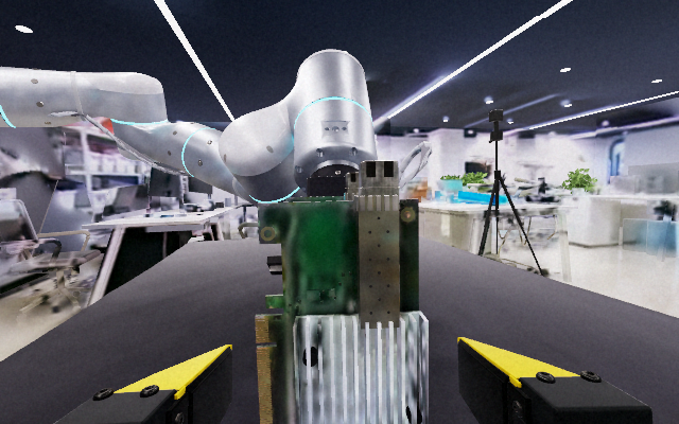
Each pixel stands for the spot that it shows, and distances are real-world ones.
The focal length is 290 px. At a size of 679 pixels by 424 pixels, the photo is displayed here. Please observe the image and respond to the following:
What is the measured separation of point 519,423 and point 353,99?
1.066ft

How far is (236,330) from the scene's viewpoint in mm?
328

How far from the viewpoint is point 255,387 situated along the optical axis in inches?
9.12

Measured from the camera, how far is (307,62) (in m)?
0.389

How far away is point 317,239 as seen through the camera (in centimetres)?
11.4

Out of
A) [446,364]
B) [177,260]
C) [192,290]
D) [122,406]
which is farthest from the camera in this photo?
[177,260]

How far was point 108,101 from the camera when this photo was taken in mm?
549

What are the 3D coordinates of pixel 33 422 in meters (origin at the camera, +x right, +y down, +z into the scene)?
(-0.211, 0.145, 0.201)

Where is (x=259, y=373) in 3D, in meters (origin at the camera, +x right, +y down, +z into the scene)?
(-0.032, 0.065, 0.118)

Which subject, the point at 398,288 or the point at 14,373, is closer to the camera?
the point at 398,288

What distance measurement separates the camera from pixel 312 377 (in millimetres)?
115

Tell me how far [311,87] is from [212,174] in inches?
9.66

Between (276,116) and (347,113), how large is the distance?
0.114 metres

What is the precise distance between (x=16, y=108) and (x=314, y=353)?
2.285 ft

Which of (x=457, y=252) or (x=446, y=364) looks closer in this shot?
(x=446, y=364)

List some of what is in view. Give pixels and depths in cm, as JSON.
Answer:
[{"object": "network port card", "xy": [350, 376], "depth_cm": 11.5}, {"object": "silver optical module", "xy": [375, 181], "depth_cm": 10.4}]

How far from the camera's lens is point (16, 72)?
492 mm

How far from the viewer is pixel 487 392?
0.273 feet
